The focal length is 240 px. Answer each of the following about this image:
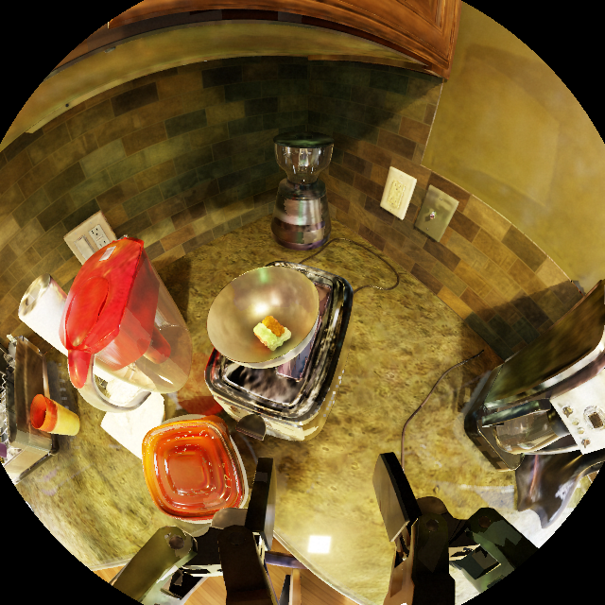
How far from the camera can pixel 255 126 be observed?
484 millimetres

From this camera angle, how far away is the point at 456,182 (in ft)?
1.21

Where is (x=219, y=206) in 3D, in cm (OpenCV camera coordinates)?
(-23.3, -27.1, 59.8)

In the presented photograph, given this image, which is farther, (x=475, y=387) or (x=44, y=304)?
(x=475, y=387)

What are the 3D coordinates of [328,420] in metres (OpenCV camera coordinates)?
(0.047, 0.214, 0.390)

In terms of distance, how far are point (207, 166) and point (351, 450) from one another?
698 mm

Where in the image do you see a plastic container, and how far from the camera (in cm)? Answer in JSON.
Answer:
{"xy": [189, 457], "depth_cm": 25.9}

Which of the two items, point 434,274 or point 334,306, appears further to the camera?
point 434,274

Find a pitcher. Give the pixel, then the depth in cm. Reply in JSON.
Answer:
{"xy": [156, 357], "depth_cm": 29.6}

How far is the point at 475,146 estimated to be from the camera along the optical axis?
28.8 centimetres

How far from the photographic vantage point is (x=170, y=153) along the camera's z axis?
40.1cm

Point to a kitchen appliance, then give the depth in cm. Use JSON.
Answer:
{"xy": [309, 216], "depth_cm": 56.7}

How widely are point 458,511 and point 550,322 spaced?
1.426 feet

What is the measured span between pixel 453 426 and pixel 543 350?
238 millimetres

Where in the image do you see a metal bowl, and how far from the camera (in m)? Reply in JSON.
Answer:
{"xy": [281, 298], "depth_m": 0.293}

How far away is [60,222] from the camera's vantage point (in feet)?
0.98

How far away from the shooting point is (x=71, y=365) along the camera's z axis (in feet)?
0.56

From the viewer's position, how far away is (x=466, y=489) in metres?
0.28

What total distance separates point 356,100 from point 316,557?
94.4 centimetres

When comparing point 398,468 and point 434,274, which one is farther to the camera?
point 434,274

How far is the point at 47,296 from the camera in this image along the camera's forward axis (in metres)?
0.19
